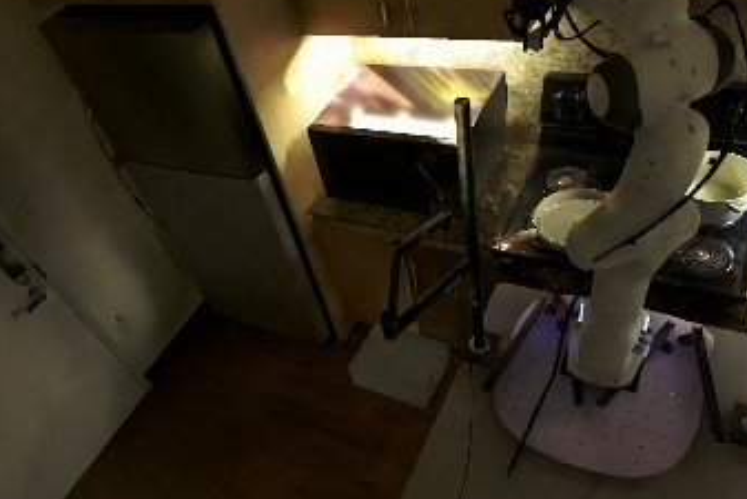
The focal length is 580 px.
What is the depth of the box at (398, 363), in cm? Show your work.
Real span ≈ 40.8 cm
Opposite edges: (359, 349), (440, 378)
Apparent span = √((440 − 359)² + (378 − 349)²) = 86 px
Depth = focal length × real span / apparent span = 580 × 40.8 / 86 = 275.2 cm
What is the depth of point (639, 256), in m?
1.14
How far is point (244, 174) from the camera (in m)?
2.14
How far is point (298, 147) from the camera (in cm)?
225.8
